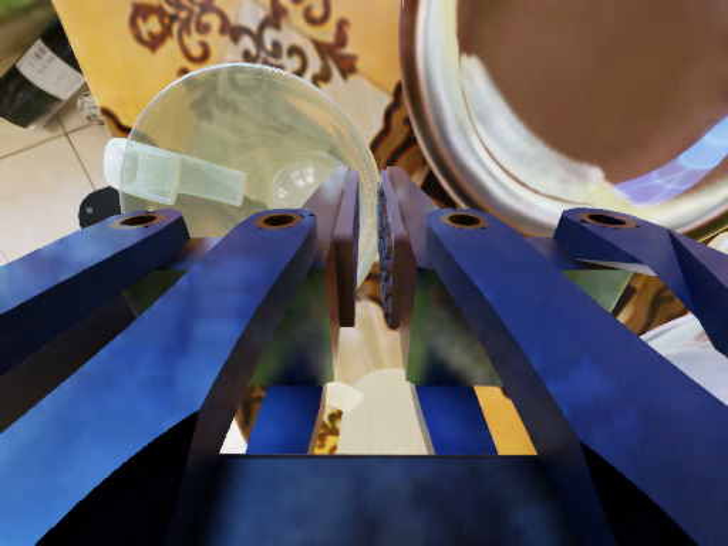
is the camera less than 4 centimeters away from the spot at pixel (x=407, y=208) No
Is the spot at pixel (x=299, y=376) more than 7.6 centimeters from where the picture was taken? No
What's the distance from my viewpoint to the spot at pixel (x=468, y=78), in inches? 6.0
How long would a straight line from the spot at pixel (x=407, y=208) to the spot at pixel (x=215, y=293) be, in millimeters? 41
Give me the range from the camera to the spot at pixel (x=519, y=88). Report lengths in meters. 0.161
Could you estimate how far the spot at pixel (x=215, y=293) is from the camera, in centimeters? 2.3
